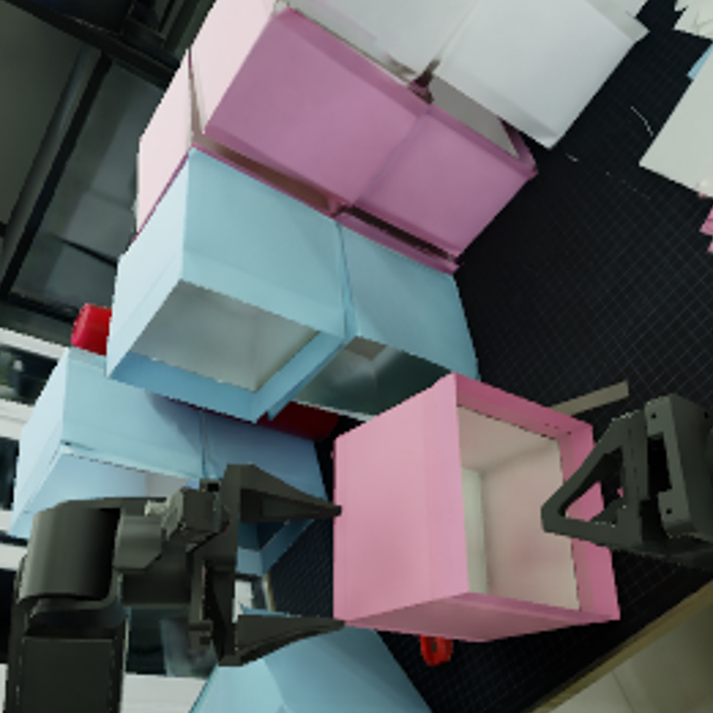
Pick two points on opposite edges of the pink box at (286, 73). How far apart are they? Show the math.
True span ≈ 21.5 cm
Endpoints: (209, 13), (390, 154)
Apparent span = √((390 - 209)² + (154 - 13)²) = 229 px
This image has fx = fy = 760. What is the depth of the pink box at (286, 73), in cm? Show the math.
Depth = focal length · true span / apparent span = 760 · 21.5 / 229 = 71.4 cm
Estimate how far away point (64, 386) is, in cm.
78.9
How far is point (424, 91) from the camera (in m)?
0.68
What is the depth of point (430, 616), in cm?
54.8
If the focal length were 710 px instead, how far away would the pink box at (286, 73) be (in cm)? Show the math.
Depth = focal length · true span / apparent span = 710 · 21.5 / 229 = 66.7 cm
